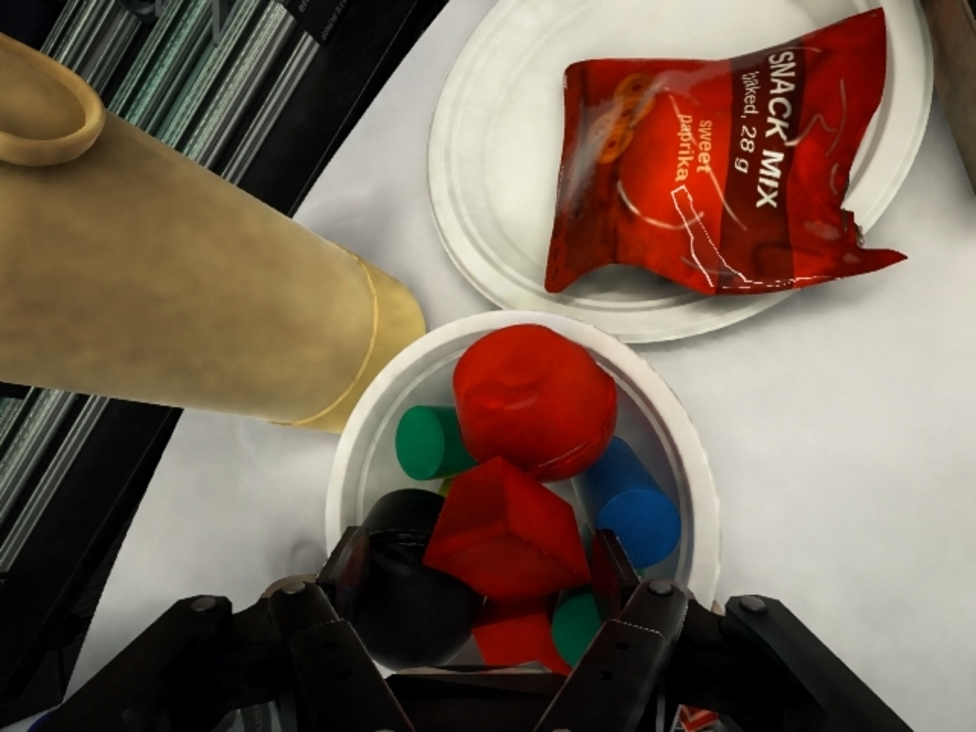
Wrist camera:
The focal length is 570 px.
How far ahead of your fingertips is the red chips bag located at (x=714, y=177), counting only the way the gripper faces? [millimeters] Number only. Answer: 45
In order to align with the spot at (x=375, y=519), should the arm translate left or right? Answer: left
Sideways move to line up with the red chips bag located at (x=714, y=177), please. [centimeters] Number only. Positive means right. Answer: +8.5
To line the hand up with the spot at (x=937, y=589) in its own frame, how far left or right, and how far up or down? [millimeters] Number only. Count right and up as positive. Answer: +161, -24
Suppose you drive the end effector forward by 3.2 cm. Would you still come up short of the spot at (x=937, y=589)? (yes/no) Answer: no
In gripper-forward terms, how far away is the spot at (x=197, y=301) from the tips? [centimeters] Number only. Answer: 0.9
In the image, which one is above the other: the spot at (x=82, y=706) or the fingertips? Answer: the fingertips
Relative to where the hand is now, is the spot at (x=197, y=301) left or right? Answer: left
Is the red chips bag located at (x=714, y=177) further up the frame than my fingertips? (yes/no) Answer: yes
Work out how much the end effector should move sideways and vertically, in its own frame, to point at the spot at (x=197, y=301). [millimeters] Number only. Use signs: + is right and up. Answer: -90, +78
